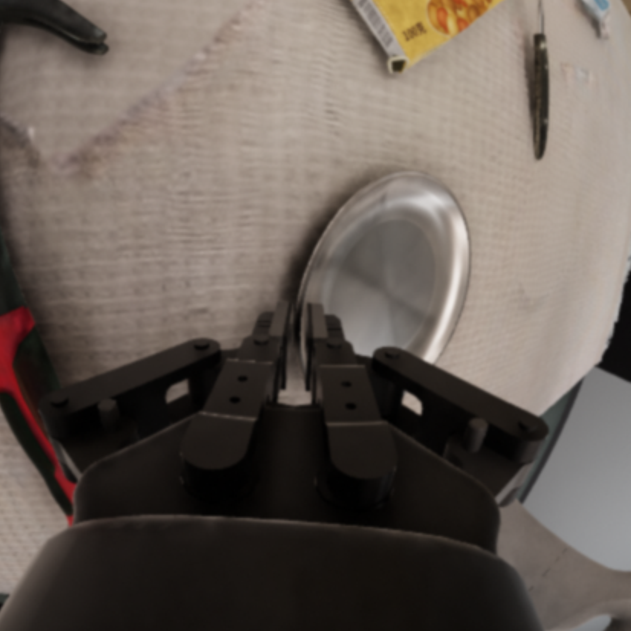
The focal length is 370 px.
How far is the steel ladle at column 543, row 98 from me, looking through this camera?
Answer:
From where the picture was taken, the steel ladle at column 543, row 98 is about 21.6 cm away.
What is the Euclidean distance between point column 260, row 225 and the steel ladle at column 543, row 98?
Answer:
The 3D distance between point column 260, row 225 and the steel ladle at column 543, row 98 comes to 25.0 cm.
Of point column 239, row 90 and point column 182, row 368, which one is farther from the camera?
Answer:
Of point column 182, row 368 and point column 239, row 90, the more distant from the viewpoint is point column 239, row 90.
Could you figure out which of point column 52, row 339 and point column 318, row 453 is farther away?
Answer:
Of point column 52, row 339 and point column 318, row 453, the one sitting further away is point column 52, row 339.
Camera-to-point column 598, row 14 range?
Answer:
The depth of point column 598, row 14 is 23.5 cm.
